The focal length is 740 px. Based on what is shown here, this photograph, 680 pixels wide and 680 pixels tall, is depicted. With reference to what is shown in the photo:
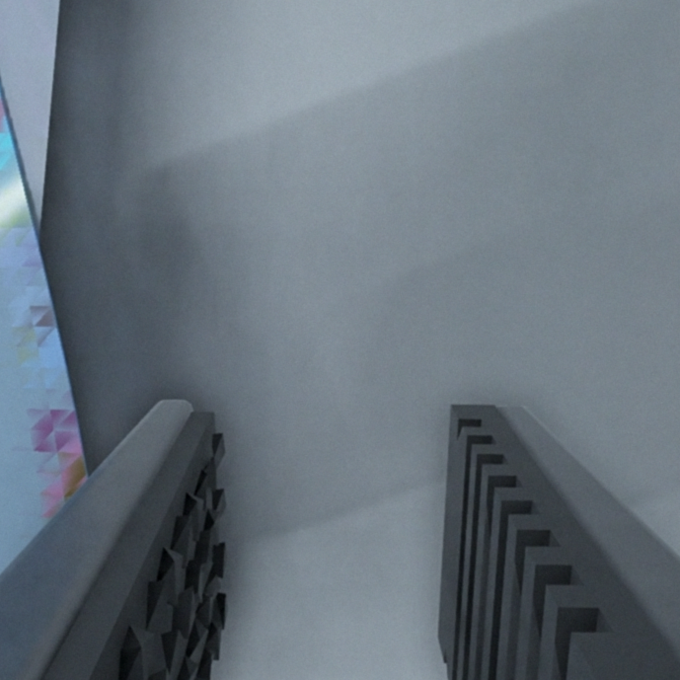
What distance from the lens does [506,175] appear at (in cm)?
9.4

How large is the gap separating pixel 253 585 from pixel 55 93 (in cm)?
6.6

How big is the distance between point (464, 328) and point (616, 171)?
2.9 centimetres

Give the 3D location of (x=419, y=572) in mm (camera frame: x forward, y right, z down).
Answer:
(88, 9, 28)

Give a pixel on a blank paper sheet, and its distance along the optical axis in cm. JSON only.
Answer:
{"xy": [10, 32], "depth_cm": 7.8}

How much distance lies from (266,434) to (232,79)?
0.149 ft

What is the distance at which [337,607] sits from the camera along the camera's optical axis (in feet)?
0.284

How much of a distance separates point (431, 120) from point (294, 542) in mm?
55

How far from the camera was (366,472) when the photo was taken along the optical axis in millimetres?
89

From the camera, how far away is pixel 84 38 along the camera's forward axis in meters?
0.094

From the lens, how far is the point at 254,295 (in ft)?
0.298

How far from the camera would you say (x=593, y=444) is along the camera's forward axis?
9.0cm

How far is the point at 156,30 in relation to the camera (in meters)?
0.095

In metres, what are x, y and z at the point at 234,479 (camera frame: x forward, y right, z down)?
(0.088, -0.013, 0.017)

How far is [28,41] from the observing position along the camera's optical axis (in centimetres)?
7.7
